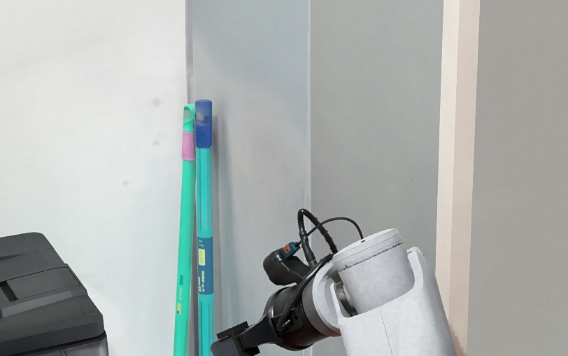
Between the point at (x=394, y=240) and the green mop handle @ (x=179, y=344), the one that lies farther from the camera is the green mop handle @ (x=179, y=344).
Between the teal broom handle @ (x=206, y=181) and the point at (x=368, y=296), the one that lies farther from the camera is the teal broom handle @ (x=206, y=181).
Between the point at (x=179, y=276) and the point at (x=40, y=314), the one that lies farther from the camera is the point at (x=179, y=276).
